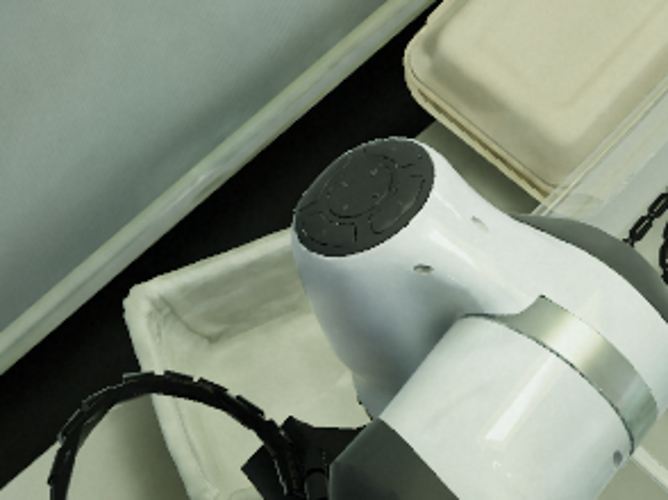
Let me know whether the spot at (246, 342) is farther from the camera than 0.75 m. yes
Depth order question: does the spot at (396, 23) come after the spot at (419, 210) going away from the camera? yes
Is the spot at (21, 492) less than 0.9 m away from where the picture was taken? no
